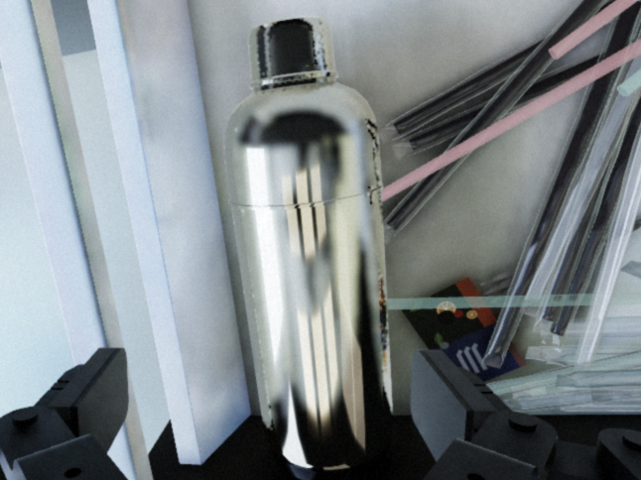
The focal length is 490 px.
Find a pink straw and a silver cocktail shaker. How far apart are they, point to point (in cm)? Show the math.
Pink straw: at (603, 20), depth ≈ 20.8 cm
Silver cocktail shaker: at (324, 166), depth ≈ 19.8 cm
Offset across the image ≈ 13.7 cm
Depth offset = 20.8 − 19.8 = 1.0 cm
Straight-line distance = √(offset across the image² + depth offset²) = √(13.7² + 1.0²) = 13.7 cm
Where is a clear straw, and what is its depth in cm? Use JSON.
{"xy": [618, 227], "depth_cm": 22.2}
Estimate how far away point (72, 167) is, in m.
0.180
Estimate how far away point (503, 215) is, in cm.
25.5
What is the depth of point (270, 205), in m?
0.206
